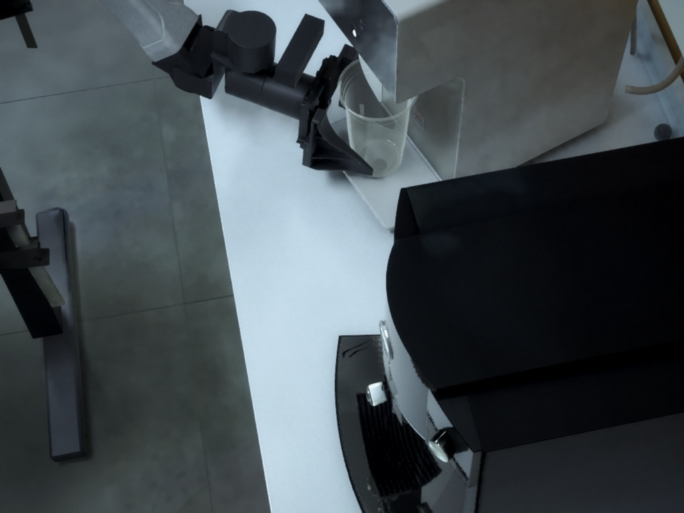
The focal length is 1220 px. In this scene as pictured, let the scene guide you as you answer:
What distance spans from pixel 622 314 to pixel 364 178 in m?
0.534

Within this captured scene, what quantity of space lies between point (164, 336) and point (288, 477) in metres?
1.107

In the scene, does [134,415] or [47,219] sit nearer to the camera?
[134,415]

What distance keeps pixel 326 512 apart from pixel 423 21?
1.744 feet

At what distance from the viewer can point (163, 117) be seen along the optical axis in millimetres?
2697

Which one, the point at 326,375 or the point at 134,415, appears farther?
the point at 134,415

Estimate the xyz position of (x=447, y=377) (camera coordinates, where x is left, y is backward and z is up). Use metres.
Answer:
(-0.090, -1.034, -0.102)

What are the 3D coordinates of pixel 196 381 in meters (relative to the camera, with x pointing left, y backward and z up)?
(0.282, -2.354, -0.242)

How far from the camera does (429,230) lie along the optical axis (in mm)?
1133

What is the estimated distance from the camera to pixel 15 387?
2.355 meters

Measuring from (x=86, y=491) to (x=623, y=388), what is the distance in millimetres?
1429

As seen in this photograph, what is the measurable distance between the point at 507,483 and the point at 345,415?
0.938 feet

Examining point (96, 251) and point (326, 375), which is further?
point (96, 251)

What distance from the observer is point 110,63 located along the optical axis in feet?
9.130

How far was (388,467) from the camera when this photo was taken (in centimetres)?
130.2

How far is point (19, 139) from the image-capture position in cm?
267.3

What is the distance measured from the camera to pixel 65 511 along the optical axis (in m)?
2.221

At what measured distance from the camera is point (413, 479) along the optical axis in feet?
4.245

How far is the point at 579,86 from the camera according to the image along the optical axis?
146.7 cm

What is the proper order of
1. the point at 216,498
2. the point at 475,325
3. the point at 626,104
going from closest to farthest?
1. the point at 475,325
2. the point at 626,104
3. the point at 216,498

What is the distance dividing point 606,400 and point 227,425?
4.449ft

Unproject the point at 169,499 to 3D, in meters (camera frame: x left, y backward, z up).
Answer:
(0.315, -2.230, -0.444)

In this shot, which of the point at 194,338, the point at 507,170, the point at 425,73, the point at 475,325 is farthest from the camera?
the point at 194,338
